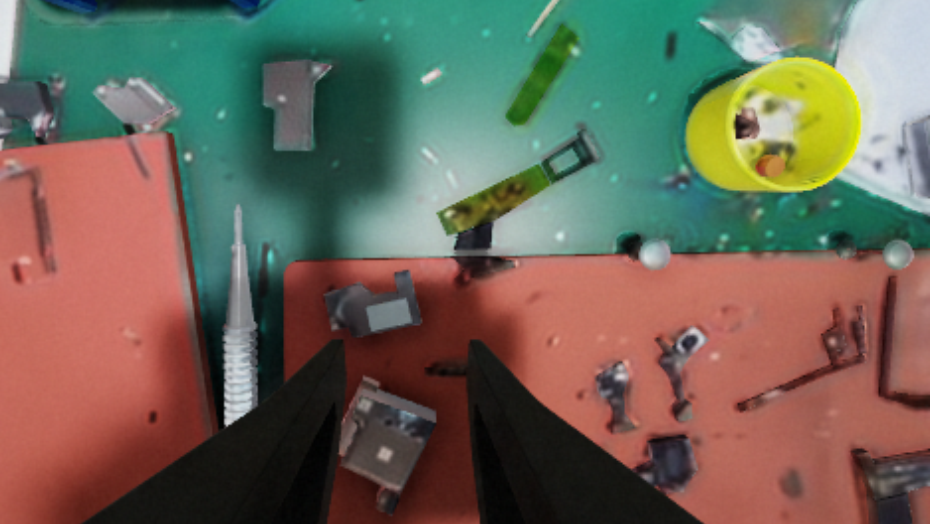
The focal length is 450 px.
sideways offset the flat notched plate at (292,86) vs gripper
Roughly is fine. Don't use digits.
four centimetres to the left
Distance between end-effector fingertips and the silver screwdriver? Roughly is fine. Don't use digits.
eight centimetres
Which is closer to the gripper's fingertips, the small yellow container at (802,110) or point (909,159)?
the small yellow container
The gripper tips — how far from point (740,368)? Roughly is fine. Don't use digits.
thirteen centimetres
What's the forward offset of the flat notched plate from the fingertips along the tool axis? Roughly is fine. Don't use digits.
eight centimetres
